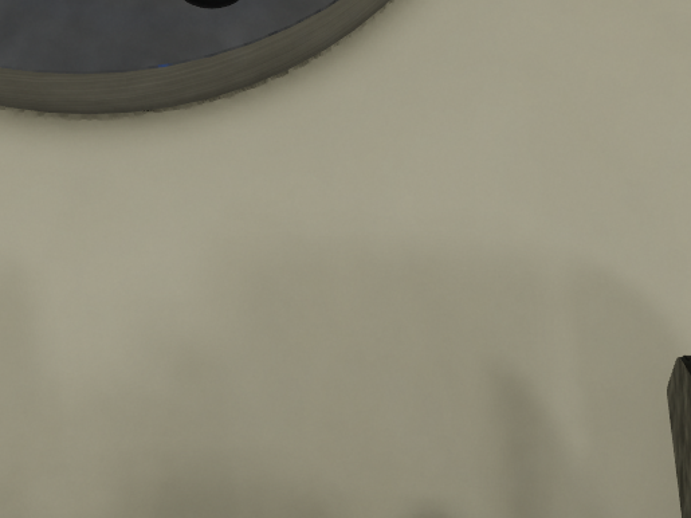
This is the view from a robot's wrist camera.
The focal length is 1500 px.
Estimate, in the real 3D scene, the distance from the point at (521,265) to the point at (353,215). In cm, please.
2.7 centimeters
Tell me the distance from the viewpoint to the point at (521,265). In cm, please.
23.2 centimeters
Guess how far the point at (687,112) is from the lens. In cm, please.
24.3 centimeters
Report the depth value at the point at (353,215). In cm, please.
23.4 centimeters
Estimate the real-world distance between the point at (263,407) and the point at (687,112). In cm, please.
8.3 centimeters
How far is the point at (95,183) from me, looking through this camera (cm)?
23.3 centimeters
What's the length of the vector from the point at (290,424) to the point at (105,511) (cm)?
3.0 centimeters
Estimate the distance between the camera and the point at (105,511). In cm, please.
21.5 centimeters
